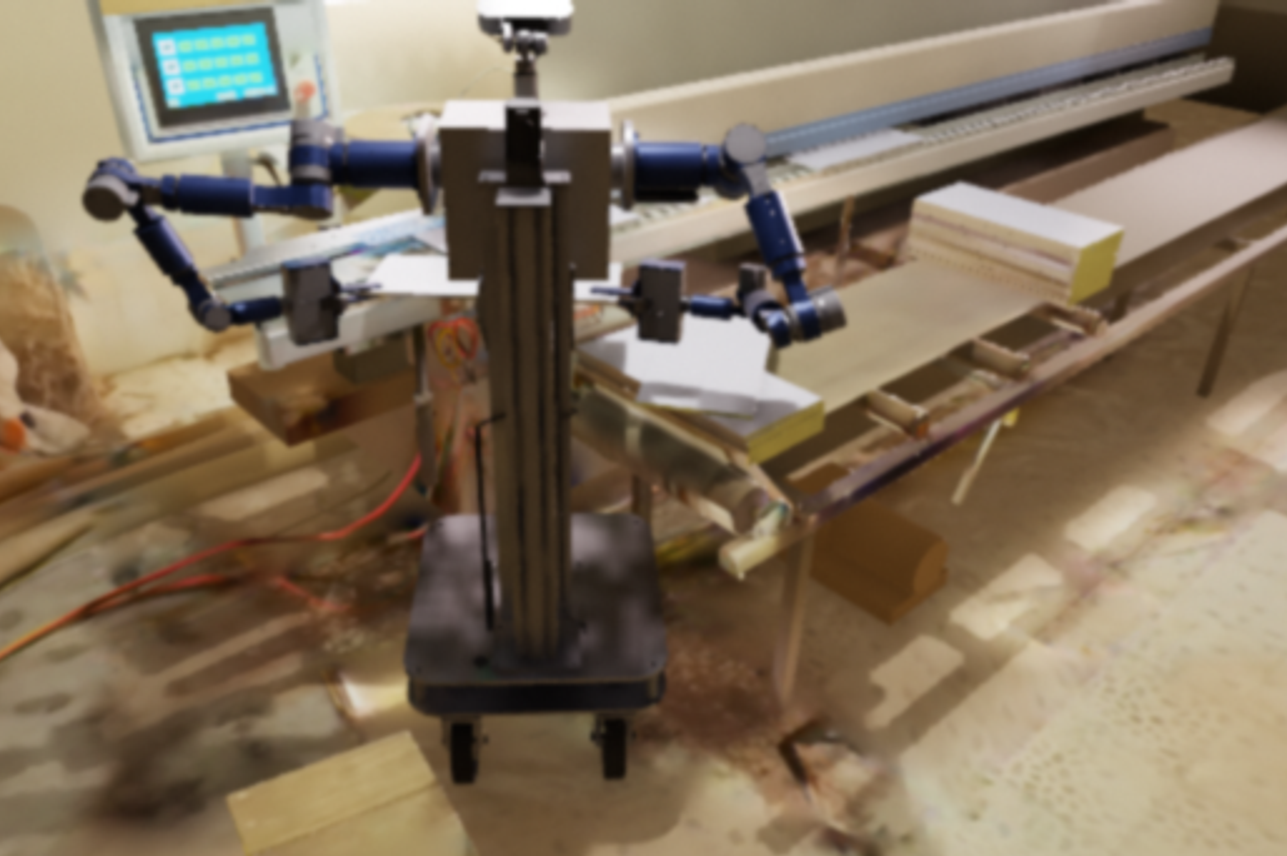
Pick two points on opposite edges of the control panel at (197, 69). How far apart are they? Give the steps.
Physical span ≈ 45.5 cm
Endpoints: (105, 84), (332, 49)
Apparent span = √((332 - 105)² + (84 - 49)²) = 230 px
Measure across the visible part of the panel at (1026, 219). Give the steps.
Physical span ≈ 51.1 cm
Endpoints: (929, 192), (1107, 242)
Apparent span = √((1107 - 929)² + (242 - 192)²) = 185 px
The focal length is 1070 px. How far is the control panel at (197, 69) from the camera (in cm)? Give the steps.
Depth = focal length · physical span / apparent span = 1070 · 45.5 / 230 = 211.7 cm
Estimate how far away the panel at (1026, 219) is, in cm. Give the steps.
Depth = focal length · physical span / apparent span = 1070 · 51.1 / 185 = 295.6 cm
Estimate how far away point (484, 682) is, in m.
2.026
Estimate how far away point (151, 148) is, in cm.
215.2
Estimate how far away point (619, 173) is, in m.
1.829
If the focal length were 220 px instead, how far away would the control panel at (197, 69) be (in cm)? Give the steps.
Depth = focal length · physical span / apparent span = 220 · 45.5 / 230 = 43.5 cm
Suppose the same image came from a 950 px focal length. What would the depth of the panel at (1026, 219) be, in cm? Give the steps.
Depth = focal length · physical span / apparent span = 950 · 51.1 / 185 = 262.4 cm
